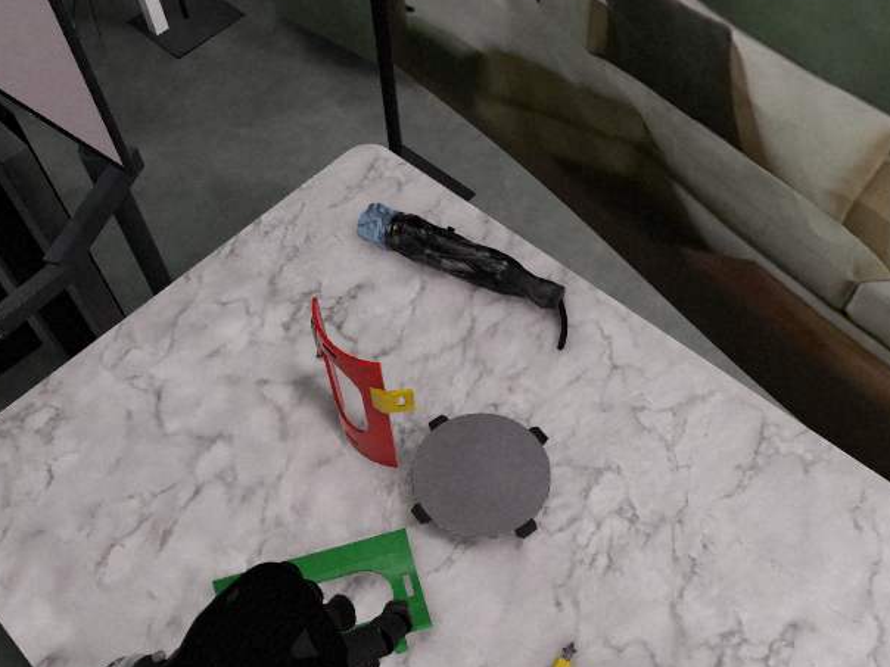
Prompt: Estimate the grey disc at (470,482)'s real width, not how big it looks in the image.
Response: About 0.131 meters, judging by the image.

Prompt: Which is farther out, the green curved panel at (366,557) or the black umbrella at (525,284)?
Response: It would be the black umbrella.

